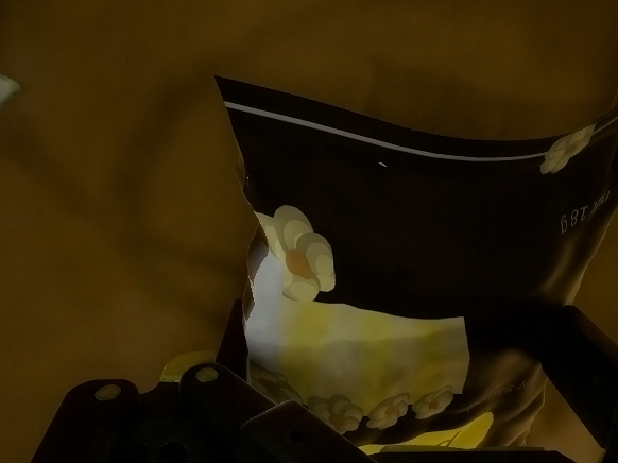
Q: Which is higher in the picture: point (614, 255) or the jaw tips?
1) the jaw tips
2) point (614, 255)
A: 2
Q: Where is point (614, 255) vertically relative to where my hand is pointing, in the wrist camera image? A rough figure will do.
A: 1 cm up
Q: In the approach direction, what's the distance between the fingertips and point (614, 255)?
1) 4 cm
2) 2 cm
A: 2
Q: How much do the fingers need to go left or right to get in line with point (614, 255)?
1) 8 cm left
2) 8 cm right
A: 2
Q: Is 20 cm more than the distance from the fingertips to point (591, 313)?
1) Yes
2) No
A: 1
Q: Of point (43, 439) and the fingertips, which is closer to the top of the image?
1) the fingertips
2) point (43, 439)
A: 1
